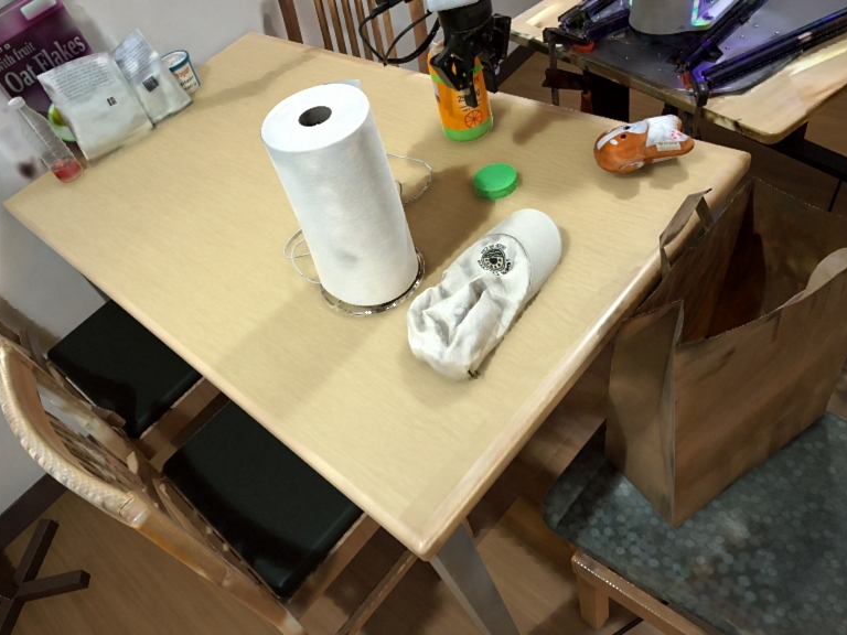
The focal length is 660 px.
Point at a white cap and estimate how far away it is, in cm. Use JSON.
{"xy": [484, 313], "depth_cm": 84.2}
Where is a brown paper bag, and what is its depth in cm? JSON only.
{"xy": [722, 358], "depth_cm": 74.6}
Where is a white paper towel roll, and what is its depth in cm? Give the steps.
Location: (374, 235)
Edges: (296, 217), (395, 183)
Span in the image = √((395 − 296)² + (217 − 183)²) = 105 px
Real span ≈ 13.8 cm
Depth = focal length × real span / span in the image = 660 × 13.8 / 105 = 86.7 cm
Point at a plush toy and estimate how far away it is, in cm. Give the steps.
Location: (621, 153)
Edges: (636, 122), (648, 162)
Span in the image = √((648 − 636)² + (162 − 122)²) = 42 px
Real span ≈ 6.4 cm
Depth = focal length × real span / span in the image = 660 × 6.4 / 42 = 100.6 cm
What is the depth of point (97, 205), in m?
1.359
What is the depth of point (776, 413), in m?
0.897
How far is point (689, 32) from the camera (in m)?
1.226
